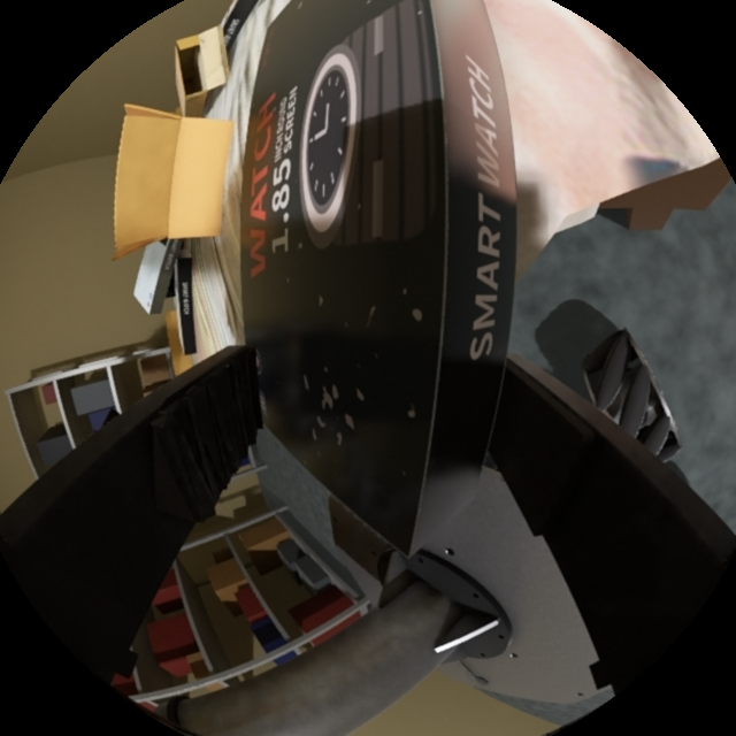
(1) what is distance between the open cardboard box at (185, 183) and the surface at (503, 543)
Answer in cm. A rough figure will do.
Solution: 45 centimetres
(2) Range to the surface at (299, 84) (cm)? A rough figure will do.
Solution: 5 centimetres
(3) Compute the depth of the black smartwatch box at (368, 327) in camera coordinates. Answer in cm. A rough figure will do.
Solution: 5 centimetres
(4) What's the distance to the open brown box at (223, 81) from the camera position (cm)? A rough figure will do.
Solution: 20 centimetres
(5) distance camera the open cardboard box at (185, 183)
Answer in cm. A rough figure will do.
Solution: 18 centimetres
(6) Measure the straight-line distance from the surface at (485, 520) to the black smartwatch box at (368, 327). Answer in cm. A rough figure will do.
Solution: 26 centimetres
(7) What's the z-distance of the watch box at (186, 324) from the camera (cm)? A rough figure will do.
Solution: 47 centimetres
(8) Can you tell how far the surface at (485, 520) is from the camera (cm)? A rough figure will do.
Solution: 23 centimetres
